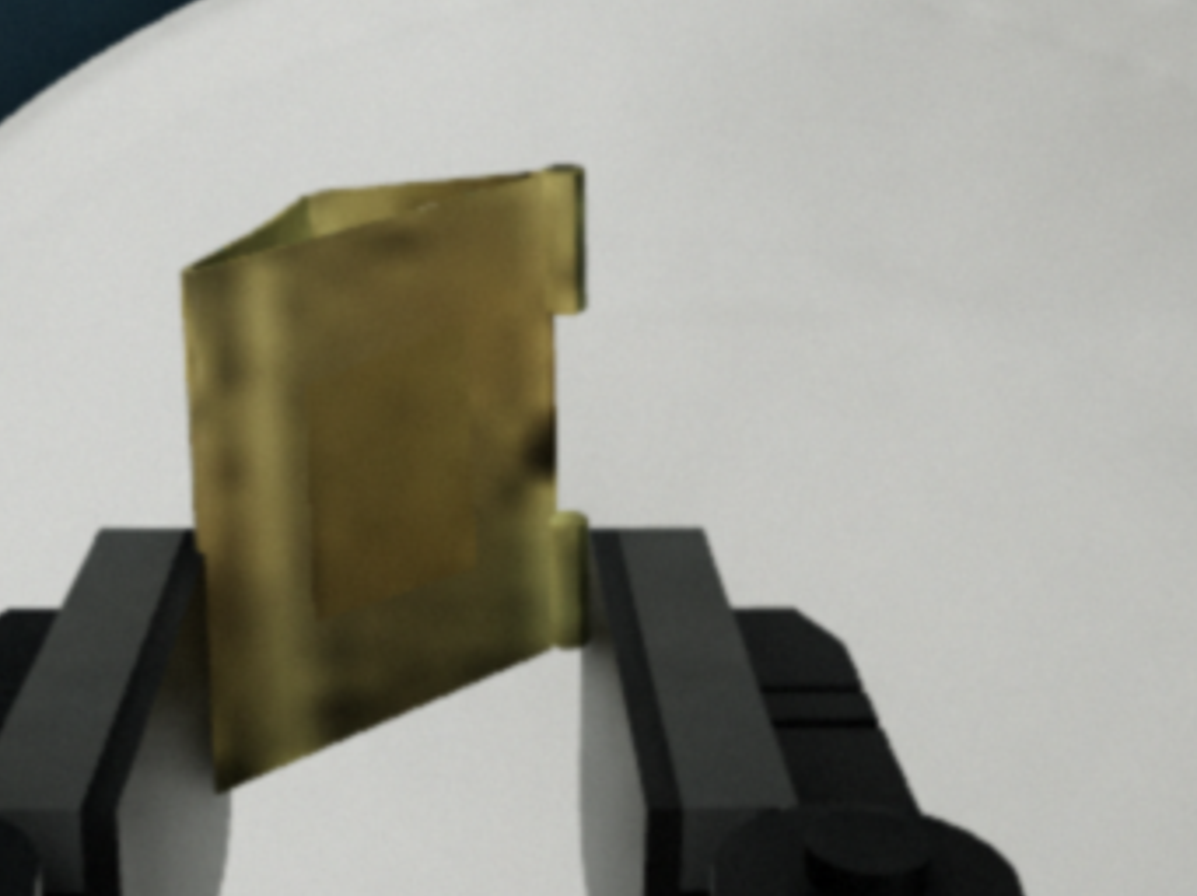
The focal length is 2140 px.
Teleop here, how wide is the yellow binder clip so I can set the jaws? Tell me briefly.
Roughly 2.0 cm.
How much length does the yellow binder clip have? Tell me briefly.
It measures roughly 3.0 cm.
